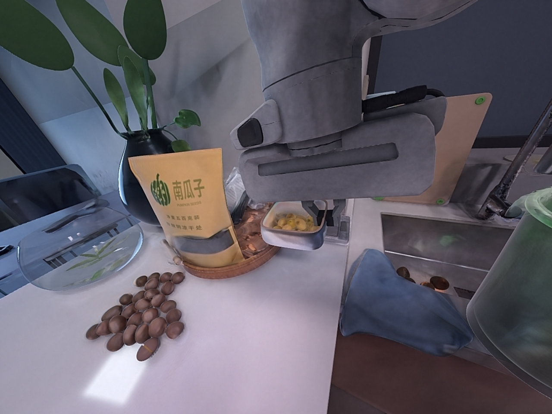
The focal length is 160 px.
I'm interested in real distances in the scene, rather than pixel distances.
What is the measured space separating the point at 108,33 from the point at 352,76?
0.611 metres

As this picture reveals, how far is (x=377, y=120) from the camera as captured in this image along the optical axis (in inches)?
5.51

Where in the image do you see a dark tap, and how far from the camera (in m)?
(499, 193), 0.530 m

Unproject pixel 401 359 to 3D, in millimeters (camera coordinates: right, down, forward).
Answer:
(343, 417, 447)

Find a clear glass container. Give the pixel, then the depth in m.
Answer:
(102,236), 0.324 m

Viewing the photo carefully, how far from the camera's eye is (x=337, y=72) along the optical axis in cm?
11.7

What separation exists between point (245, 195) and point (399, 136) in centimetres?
36.1

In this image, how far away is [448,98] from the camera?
0.544 m

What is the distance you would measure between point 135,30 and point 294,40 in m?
0.452

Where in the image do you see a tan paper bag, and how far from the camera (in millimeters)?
[191, 203], 263 millimeters

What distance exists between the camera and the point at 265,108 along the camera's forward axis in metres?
0.144

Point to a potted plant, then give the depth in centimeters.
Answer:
[32,43], 27.8 centimeters

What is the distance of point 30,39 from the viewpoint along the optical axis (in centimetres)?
27.5

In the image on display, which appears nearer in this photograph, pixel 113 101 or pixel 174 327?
pixel 174 327

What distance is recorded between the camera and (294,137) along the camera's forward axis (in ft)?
0.466

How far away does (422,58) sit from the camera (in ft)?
2.282

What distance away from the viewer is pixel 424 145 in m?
0.134

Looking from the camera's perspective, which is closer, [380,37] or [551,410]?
[551,410]

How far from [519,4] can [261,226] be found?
1146 millimetres

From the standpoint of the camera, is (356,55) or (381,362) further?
(381,362)

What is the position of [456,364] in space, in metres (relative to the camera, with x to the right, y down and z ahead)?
(0.409, 0.356, 0.370)

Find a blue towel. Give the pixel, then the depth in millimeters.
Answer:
(406,311), 350 millimeters
